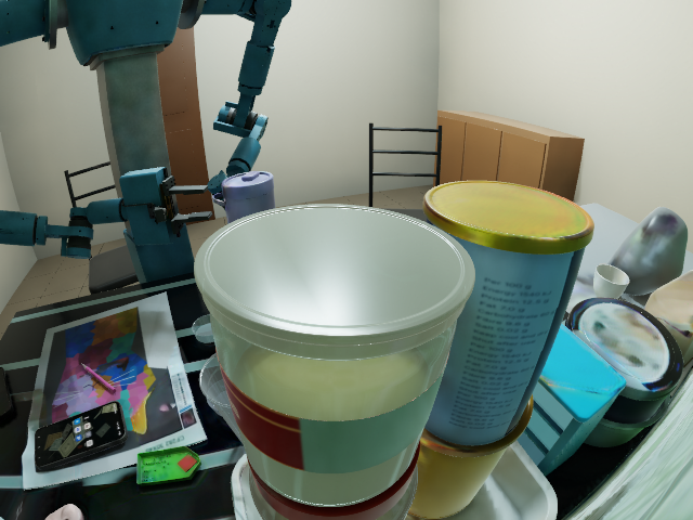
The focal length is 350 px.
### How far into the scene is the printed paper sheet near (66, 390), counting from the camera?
Approx. 0.428 meters

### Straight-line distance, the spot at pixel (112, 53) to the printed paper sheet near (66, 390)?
Approx. 0.640 meters

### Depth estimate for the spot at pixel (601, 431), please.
Approx. 0.322 meters

